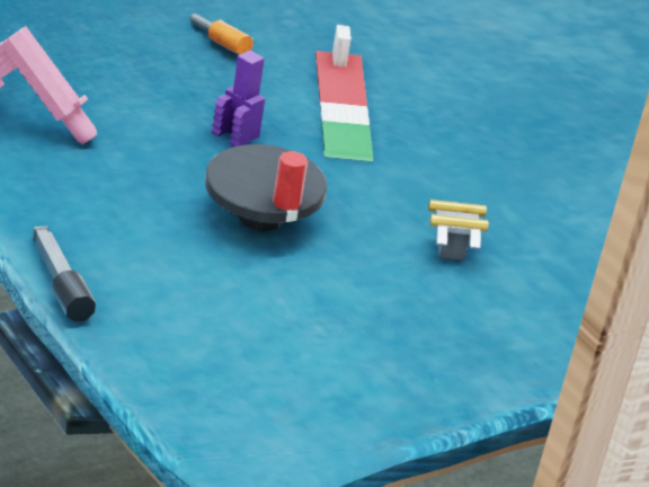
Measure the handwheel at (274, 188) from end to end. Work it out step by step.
Physical span ≈ 8.3 cm
Edges: (206, 188), (326, 188)
Apparent span = 326 - 206 = 120 px
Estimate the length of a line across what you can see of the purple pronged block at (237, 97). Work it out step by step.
Physical span ≈ 3.2 cm
Edges: (221, 95), (264, 101)
Apparent span = sqrt((264 - 221)^2 + (101 - 95)^2) = 43 px
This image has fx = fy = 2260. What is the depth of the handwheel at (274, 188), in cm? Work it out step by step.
Depth = focal length * physical span / apparent span = 2260 * 8.3 / 120 = 156.3 cm
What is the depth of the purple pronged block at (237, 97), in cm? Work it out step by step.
Depth = focal length * physical span / apparent span = 2260 * 3.2 / 43 = 168.2 cm
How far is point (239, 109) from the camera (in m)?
1.635
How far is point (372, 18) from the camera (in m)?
1.839
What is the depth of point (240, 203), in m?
1.529
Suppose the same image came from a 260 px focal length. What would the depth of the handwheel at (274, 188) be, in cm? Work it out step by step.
Depth = focal length * physical span / apparent span = 260 * 8.3 / 120 = 18.0 cm
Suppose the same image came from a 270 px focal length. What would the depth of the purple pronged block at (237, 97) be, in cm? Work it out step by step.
Depth = focal length * physical span / apparent span = 270 * 3.2 / 43 = 20.1 cm
